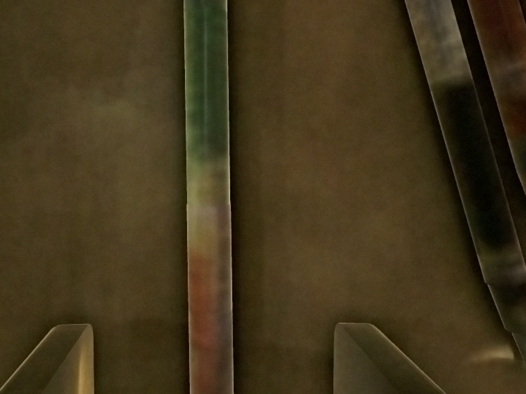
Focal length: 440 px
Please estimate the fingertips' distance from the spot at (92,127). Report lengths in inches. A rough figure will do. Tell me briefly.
Something like 2 inches.
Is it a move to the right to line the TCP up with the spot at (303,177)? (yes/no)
yes
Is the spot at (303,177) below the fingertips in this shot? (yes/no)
No.
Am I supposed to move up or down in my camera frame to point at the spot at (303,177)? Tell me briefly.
Needs to go up.
